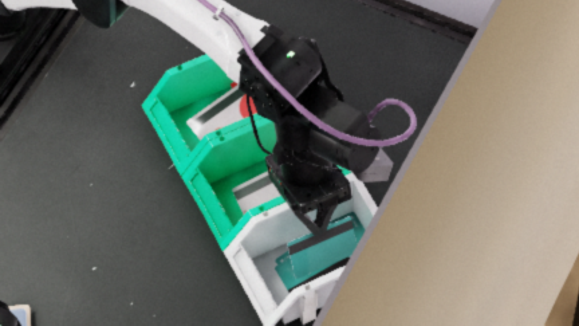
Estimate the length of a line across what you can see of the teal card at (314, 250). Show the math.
True span: about 8.6 cm
Edge pixels: (291, 261), (355, 233)
Span in pixels = sqrt((355 - 291)^2 + (261 - 233)^2) = 70 px
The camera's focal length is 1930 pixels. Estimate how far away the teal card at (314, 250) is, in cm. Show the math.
Depth = focal length * true span / span in pixels = 1930 * 8.6 / 70 = 237.1 cm
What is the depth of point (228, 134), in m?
2.371
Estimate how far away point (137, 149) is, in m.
2.456
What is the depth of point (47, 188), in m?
2.425
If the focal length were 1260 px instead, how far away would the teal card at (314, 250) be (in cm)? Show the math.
Depth = focal length * true span / span in pixels = 1260 * 8.6 / 70 = 154.8 cm
